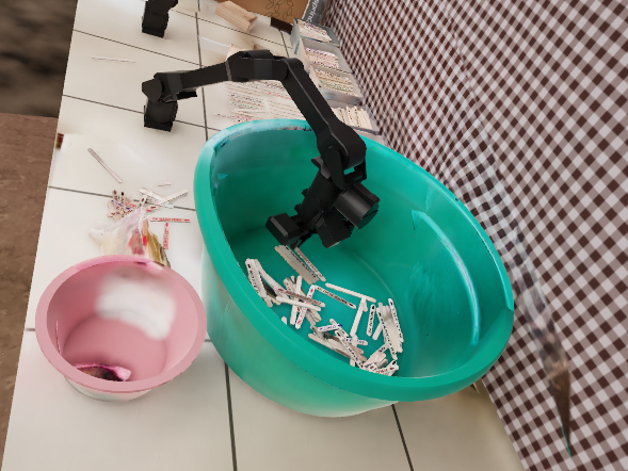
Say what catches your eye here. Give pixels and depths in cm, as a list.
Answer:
- green plastic basin [461,337]: 89.5 cm
- pink plastic bowl [145,308]: 82.2 cm

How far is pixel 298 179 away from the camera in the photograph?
1.028 m

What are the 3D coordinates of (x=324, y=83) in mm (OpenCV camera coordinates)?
(34, -489, 1611)

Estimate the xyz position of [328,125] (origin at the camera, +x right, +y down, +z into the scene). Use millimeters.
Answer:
(26, -191, 867)

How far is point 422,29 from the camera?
1.309m

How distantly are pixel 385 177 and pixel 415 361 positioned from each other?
38.2 cm

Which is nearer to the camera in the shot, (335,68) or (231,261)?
(231,261)

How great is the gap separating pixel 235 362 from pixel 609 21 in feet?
2.713

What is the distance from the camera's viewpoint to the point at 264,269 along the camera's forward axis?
1012 millimetres

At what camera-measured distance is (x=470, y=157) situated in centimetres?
107.2

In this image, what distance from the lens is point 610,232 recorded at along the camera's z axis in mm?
784

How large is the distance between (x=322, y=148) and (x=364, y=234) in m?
0.295

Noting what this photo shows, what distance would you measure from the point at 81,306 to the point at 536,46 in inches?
36.48

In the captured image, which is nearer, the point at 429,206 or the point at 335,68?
the point at 429,206

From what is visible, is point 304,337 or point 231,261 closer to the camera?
point 231,261

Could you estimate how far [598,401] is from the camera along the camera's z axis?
0.791 meters

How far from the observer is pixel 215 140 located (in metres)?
0.827

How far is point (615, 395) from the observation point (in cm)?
76.7
